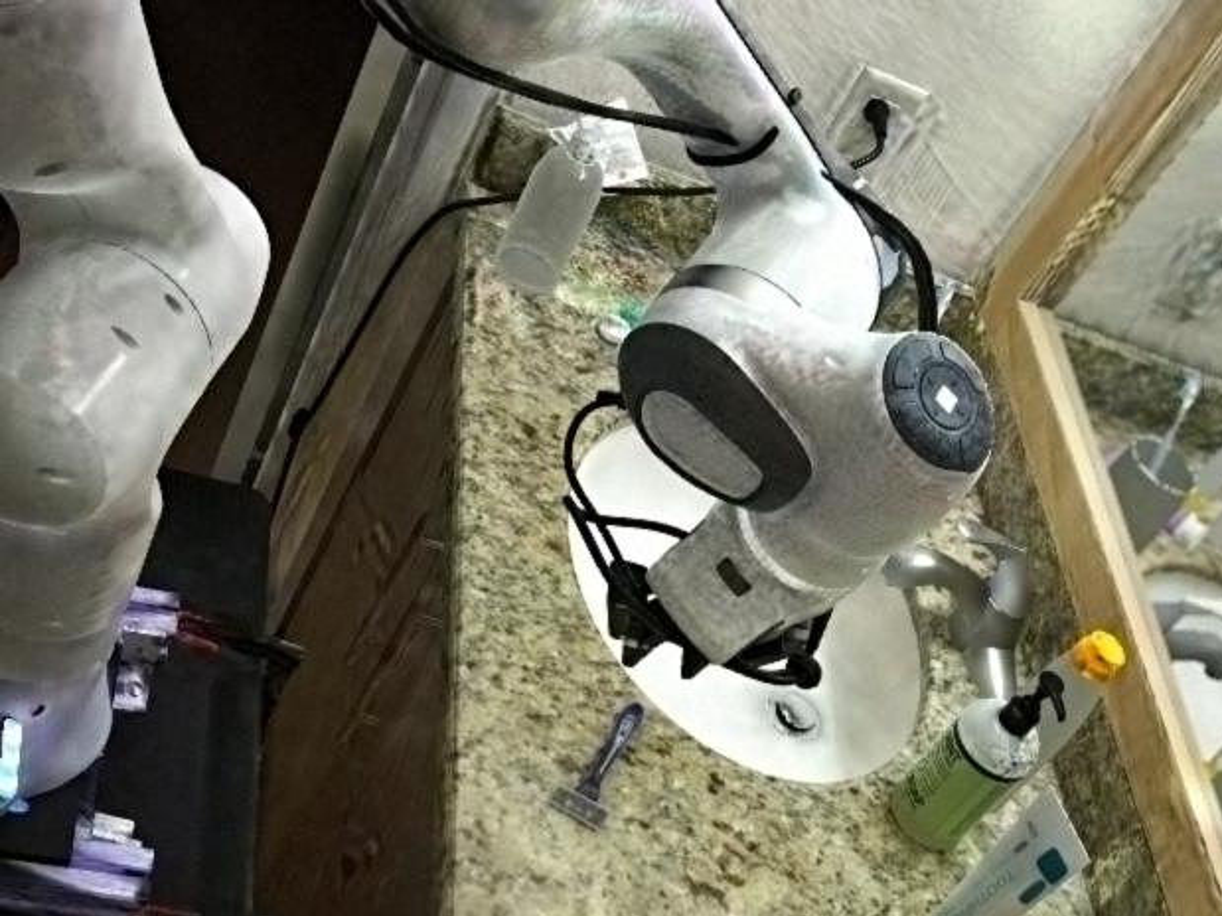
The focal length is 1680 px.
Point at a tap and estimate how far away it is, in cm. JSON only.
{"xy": [993, 618], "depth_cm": 148.5}
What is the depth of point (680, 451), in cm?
81.7
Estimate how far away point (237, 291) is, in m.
0.902
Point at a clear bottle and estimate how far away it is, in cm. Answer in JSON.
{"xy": [547, 206], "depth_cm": 149.3}
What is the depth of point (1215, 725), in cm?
131.5
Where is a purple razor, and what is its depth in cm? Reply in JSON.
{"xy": [583, 796], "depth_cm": 118.1}
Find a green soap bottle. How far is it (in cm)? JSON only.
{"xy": [948, 784], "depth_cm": 128.3}
